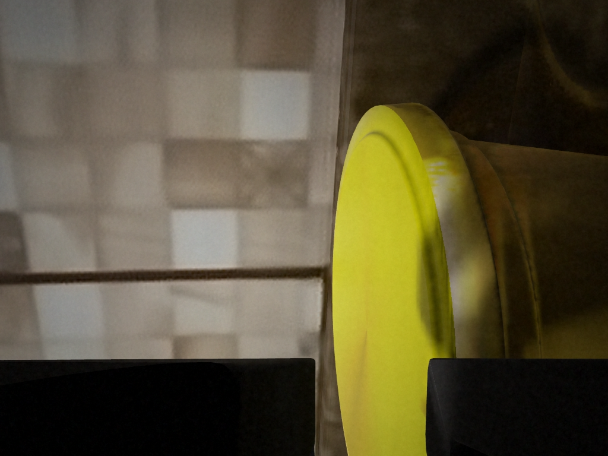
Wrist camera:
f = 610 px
How much up-down offset separates the spot at pixel <603, 170> from the TCP's approach line in the tool frame? Reply in plain English.
To bring the jaws onto the spot at pixel <603, 170> vertically in the wrist view, the gripper should travel 31mm up.
In the image, to point at the spot at pixel <435, 255>, up or down for the end effector? Reply in plain English.
Pointing the TCP at the spot at pixel <435, 255> means moving it in the image up.
From the jaws, how far left or right is the spot at pixel <603, 170>? Reply in plain English.
The lateral offset of the spot at pixel <603, 170> from the gripper fingertips is 60mm to the right.
What distance is the spot at pixel <344, 284> from the robot's fingertips? Reply in plain English.
The spot at pixel <344, 284> lies roughly 99mm from the fingertips.
Is the spot at pixel <435, 255> to the gripper's left or to its right? Reply in plain English.
Compared with the jaws, the spot at pixel <435, 255> is off to the right.
Forward gap along the gripper's pointing direction between gripper tips and the spot at pixel <435, 255>? Reply in plain English.
The along-axis distance from the fingertips to the spot at pixel <435, 255> works out to 25mm.
